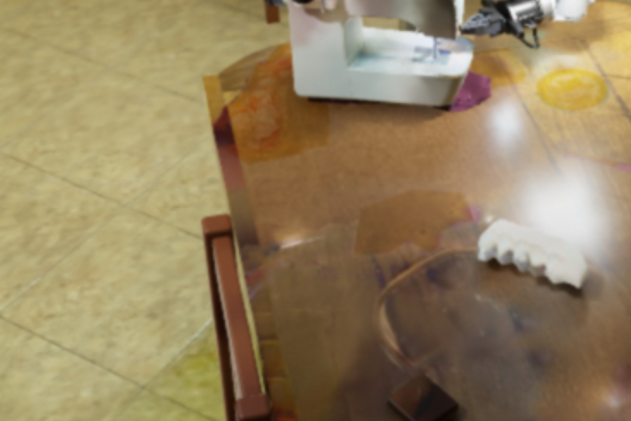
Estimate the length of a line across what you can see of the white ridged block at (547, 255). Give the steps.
True span ≈ 19.8 cm
Opposite edges: (481, 236), (587, 268)
Span in pixels = √((587 - 481)² + (268 - 236)²) = 111 px
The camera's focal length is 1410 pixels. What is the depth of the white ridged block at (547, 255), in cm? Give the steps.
Depth = focal length · true span / span in pixels = 1410 · 19.8 / 111 = 251.5 cm
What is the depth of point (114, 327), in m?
3.47
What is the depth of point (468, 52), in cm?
290.5
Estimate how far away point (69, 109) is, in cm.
419.8
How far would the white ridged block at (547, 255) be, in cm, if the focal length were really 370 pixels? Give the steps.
Depth = focal length · true span / span in pixels = 370 · 19.8 / 111 = 66.0 cm
